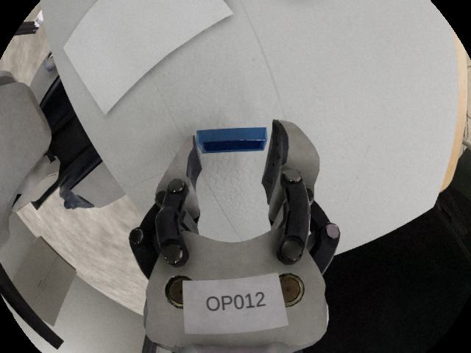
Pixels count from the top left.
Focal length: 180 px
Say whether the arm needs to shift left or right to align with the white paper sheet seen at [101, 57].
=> left
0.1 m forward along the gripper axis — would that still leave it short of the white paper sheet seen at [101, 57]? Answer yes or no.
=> no
